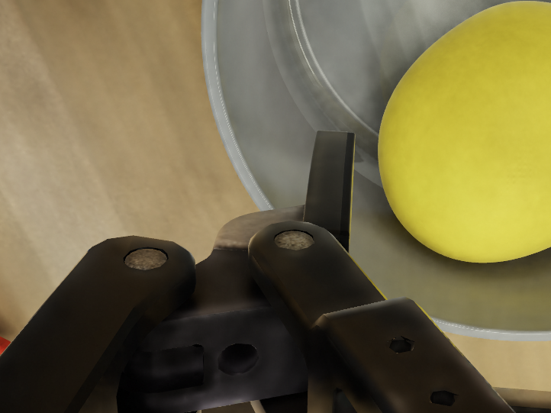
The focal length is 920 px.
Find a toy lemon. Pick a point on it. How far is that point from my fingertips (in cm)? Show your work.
Where the fingertips would meet: at (518, 180), depth: about 17.0 cm
Toy lemon: at (451, 147), depth: about 18.3 cm
Ahead = object depth - fingertip depth = 18.3 - 17.0 = 1.3 cm
Right of the fingertips: about -1.1 cm
Down from the fingertips: about -0.7 cm
Straight-line distance = sqrt(ahead^2 + right^2 + down^2) = sqrt(1.3^2 + (-1.1)^2 + (-0.7)^2) = 1.8 cm
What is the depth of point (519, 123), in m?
0.178
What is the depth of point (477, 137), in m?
0.180
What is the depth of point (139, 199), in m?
0.248
